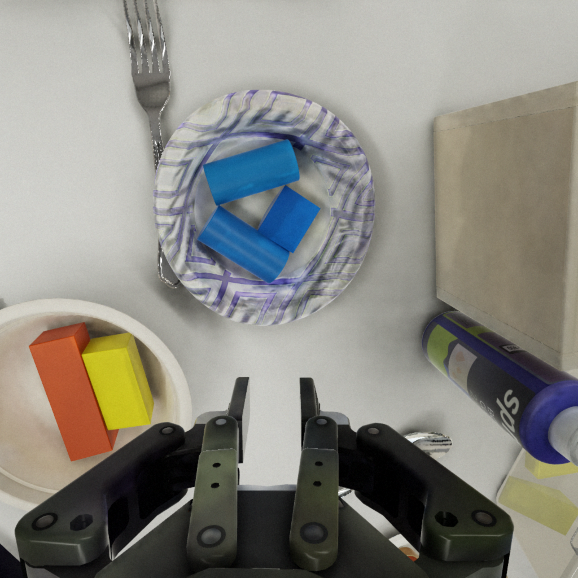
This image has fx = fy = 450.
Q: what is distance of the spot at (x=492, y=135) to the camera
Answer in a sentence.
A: The camera depth at the spot at (x=492, y=135) is 26.2 centimetres.
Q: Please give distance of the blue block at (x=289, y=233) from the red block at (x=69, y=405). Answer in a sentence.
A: From the blue block at (x=289, y=233) to the red block at (x=69, y=405) it is 19.1 centimetres.
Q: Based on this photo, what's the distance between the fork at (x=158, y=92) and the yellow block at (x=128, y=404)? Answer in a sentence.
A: Measured point to point, the fork at (x=158, y=92) and the yellow block at (x=128, y=404) are 21.2 centimetres apart.
